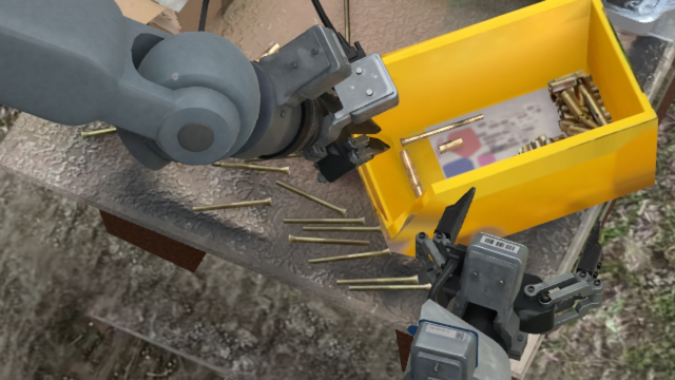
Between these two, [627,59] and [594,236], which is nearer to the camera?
[594,236]

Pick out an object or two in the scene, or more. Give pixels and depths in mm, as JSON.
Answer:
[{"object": "brass sleeve", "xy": [567, 96], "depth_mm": 2075}, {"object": "screw", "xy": [251, 204], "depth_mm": 2075}]

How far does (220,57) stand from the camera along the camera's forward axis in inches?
67.75

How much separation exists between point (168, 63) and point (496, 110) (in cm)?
46.5

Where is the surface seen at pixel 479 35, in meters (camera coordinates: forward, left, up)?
(2.014, -0.120, 0.131)

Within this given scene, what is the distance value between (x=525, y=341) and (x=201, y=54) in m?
0.319

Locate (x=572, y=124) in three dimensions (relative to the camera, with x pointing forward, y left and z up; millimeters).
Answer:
(2074, -205, 57)

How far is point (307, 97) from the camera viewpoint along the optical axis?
1794 millimetres

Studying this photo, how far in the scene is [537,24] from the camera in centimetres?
202.8

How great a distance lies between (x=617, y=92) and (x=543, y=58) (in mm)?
81

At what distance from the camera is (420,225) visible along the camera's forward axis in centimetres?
197.6

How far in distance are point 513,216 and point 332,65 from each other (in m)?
0.312

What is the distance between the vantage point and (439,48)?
2.010 m

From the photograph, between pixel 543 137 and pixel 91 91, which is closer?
pixel 91 91

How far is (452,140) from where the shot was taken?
207.8 cm

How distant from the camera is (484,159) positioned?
207.5 cm

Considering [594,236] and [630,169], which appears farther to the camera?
[630,169]

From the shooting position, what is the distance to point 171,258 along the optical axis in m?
2.303
